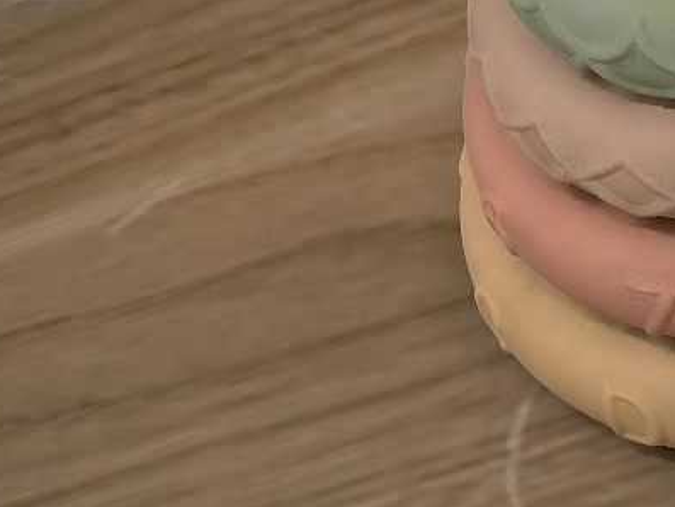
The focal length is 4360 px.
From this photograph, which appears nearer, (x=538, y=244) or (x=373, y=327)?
(x=538, y=244)

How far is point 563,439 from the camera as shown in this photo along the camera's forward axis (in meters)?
0.59

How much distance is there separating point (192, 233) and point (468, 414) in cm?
5.8

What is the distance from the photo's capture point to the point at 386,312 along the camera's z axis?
24.08 inches

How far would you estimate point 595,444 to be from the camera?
58.6 cm

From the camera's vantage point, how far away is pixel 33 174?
0.65 meters

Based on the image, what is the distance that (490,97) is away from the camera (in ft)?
1.86

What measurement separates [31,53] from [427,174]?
7.3 centimetres

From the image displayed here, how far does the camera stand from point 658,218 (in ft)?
1.84

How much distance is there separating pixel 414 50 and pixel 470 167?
0.05 meters

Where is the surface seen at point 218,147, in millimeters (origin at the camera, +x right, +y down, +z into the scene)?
(-18, -16, 642)

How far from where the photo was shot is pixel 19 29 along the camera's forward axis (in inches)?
26.36

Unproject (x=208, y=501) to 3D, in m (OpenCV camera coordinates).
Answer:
(-0.018, 0.034, 0.597)

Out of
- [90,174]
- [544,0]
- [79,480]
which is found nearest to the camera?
[544,0]

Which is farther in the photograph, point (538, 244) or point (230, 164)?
point (230, 164)

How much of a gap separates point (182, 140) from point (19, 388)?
4.9 centimetres

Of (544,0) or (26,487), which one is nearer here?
(544,0)

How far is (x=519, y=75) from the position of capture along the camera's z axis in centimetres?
56.1

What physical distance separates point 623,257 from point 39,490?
0.10 meters

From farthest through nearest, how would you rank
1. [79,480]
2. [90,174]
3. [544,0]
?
[90,174] > [79,480] > [544,0]

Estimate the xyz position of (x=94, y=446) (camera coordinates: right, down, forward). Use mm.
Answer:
(-34, 27, 609)

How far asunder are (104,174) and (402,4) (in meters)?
0.05

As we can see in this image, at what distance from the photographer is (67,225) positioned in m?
0.64
